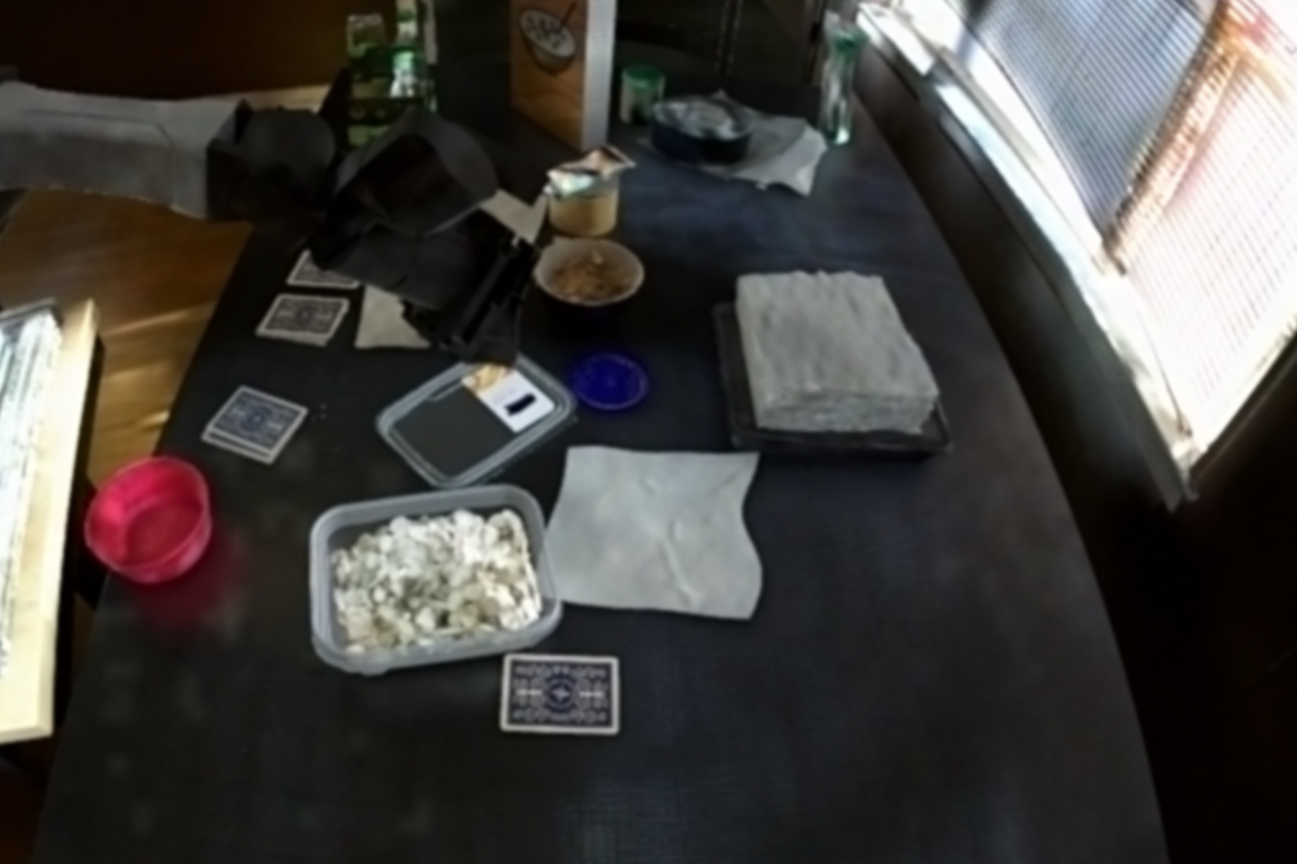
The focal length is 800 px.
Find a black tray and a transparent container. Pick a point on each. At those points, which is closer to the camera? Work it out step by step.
Black tray: pixel (913, 449), depth ≈ 70.6 cm
Transparent container: pixel (342, 635), depth ≈ 58.7 cm
Compare the depths: 58.7 < 70.6
Closer to the camera: transparent container
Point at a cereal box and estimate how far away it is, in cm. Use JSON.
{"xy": [565, 92], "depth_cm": 102.4}
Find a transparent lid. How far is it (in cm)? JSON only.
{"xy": [453, 447], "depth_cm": 73.5}
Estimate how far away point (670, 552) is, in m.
0.673
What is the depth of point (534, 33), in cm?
100.9
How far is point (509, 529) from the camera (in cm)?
62.8
